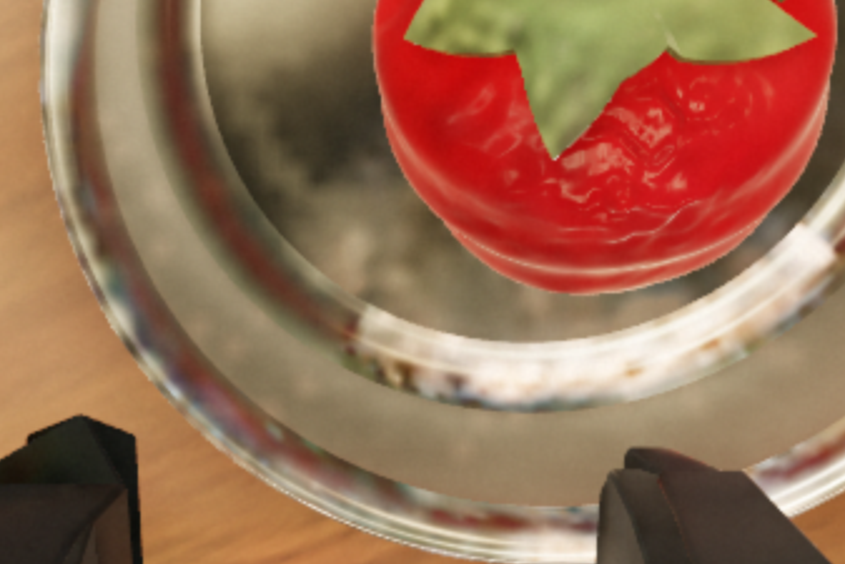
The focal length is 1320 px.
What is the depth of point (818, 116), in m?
0.11
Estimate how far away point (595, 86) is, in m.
0.10
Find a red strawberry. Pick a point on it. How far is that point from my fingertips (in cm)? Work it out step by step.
Where the fingertips would meet: pixel (364, 556), depth: about 10.1 cm
Red strawberry: pixel (535, 6), depth: about 10.4 cm
Forward = object depth - fingertip depth = 10.4 - 10.1 = 0.3 cm
Right of the fingertips: about 1.3 cm
Down from the fingertips: about -4.2 cm
Distance = sqrt(forward^2 + right^2 + down^2) = sqrt(0.3^2 + 1.3^2 + (-4.2)^2) = 4.4 cm
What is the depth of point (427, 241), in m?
0.15
